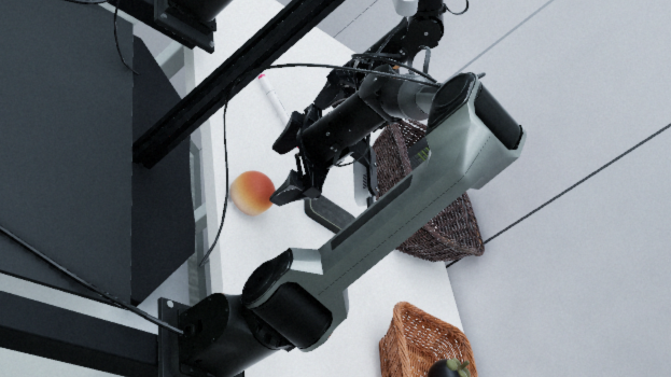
what's the real distance the dark mangosteen @ 447,372 to point 309,87
[1] 0.33 m
[2] 1.18 m
[3] 0.62 m
[4] 0.17 m
=> [3] 0.62 m
Estimate the camera's range to point 586,193.
[1] 0.69 m
[2] 1.46 m
=> [2] 1.46 m
Work out how far point 225,266 is from point 236,120.
[1] 0.31 m
[2] 0.14 m
=> [1] 0.31 m
Looking at this photo, what's the depth of the dark mangosteen @ 447,372?
[1] 1.30 m
[2] 2.76 m
=> [1] 1.30 m
distance camera point 247,186
[1] 1.75 m
[2] 1.23 m
=> [2] 1.23 m
Which is more close to camera, point 309,87 or point 225,266?
[1] point 309,87
[2] point 225,266
=> [2] point 225,266
Compute the depth of point 163,205 in camera coordinates.
[1] 2.75 m
[2] 4.32 m
[3] 1.12 m
[4] 1.75 m
=> [3] 1.12 m
